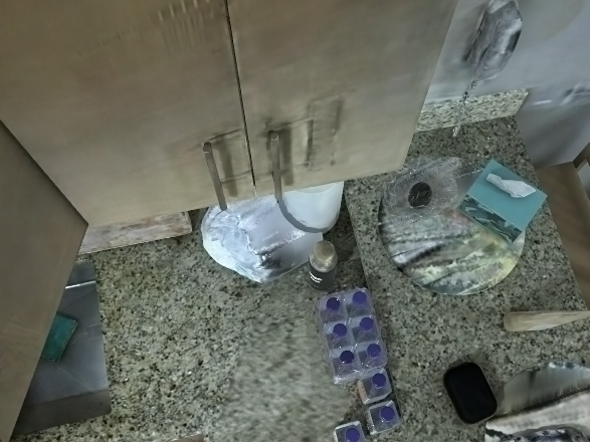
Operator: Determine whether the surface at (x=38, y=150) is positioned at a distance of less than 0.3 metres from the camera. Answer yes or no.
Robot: No
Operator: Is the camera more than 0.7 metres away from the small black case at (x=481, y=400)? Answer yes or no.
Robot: Yes
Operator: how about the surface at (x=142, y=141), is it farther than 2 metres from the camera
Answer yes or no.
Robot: No
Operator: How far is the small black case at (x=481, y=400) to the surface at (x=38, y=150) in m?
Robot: 1.03 metres
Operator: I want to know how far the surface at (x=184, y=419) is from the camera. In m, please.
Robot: 1.55 metres
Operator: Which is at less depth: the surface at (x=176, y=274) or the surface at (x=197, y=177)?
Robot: The surface at (x=197, y=177)
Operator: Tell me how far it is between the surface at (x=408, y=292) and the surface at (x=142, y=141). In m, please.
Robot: 0.86 metres
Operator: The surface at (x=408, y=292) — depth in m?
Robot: 1.53 metres
